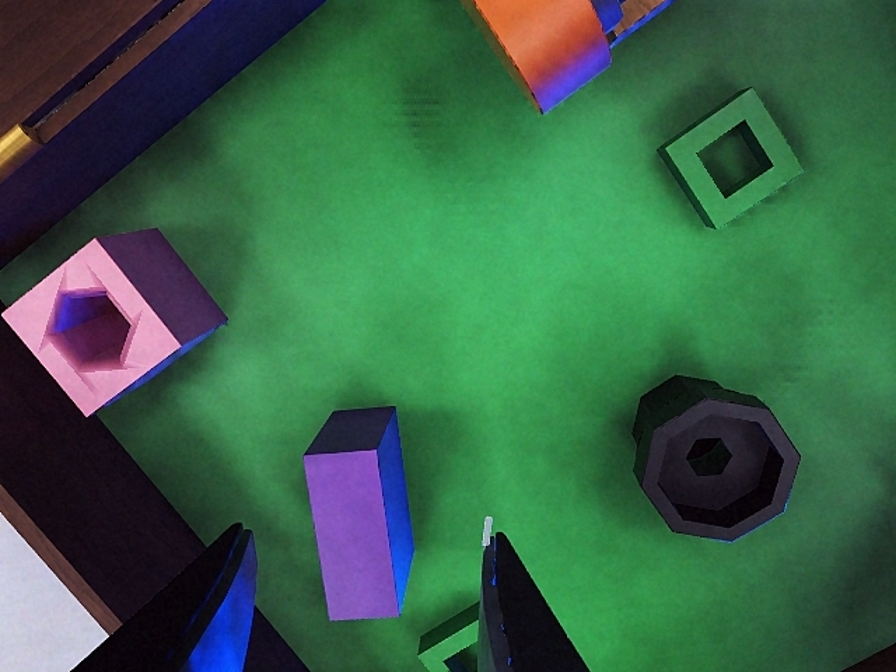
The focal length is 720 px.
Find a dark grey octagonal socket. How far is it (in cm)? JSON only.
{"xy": [763, 469], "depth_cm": 14.4}
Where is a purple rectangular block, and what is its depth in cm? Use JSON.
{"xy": [363, 490], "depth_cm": 14.3}
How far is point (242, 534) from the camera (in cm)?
10.6
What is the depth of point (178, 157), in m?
0.157
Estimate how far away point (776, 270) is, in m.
0.154
